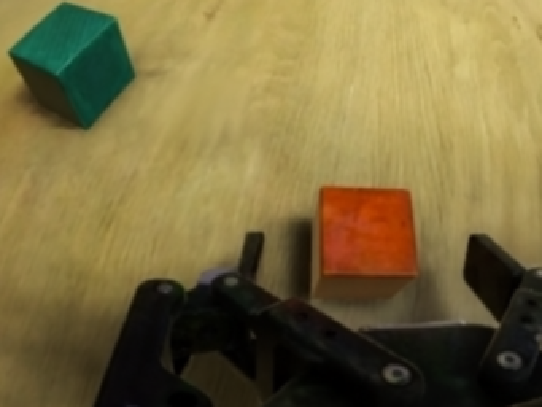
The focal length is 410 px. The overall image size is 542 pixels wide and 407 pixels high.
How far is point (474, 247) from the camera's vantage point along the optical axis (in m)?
0.15

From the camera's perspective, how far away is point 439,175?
8.41 inches

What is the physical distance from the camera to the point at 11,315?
176mm

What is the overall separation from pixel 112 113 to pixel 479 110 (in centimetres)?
23.4

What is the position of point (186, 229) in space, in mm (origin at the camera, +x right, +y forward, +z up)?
(-42, 200, -13)

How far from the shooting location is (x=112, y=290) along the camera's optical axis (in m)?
0.18

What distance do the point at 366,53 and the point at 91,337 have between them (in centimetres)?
23.7

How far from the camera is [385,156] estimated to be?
8.62 inches

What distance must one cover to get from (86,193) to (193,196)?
0.06 metres

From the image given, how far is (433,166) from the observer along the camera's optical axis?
216 millimetres

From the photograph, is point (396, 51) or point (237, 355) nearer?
point (237, 355)

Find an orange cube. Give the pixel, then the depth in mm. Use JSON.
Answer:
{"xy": [379, 242], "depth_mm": 154}

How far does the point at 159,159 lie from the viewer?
0.22 meters

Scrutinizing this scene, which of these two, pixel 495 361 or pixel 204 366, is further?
pixel 204 366

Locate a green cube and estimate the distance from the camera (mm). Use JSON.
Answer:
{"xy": [89, 80], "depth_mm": 205}

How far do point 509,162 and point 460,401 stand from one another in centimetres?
19.4

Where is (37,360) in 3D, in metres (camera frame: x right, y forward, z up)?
(-0.115, 0.168, -0.079)

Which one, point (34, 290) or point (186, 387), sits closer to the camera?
point (186, 387)

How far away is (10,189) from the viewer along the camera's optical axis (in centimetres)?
20.8
